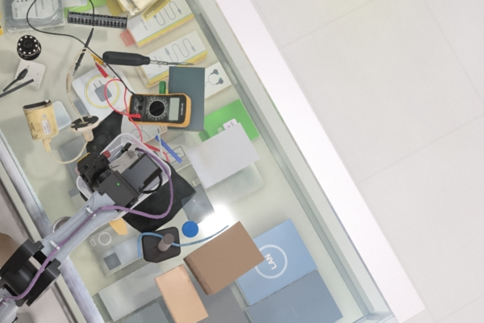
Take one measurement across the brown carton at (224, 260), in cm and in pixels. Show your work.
True span ≈ 9.9 cm
Endpoints: (210, 239), (236, 278)
Span in pixels = sqrt((236 - 210)^2 + (278 - 239)^2) = 47 px
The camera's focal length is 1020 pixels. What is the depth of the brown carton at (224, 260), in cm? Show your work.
Distance = focal length * true span / span in pixels = 1020 * 9.9 / 47 = 214.9 cm
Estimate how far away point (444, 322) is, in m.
3.22
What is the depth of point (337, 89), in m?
3.30
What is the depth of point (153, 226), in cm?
236.3
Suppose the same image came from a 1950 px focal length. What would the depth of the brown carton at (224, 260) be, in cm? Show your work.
Distance = focal length * true span / span in pixels = 1950 * 9.9 / 47 = 410.7 cm
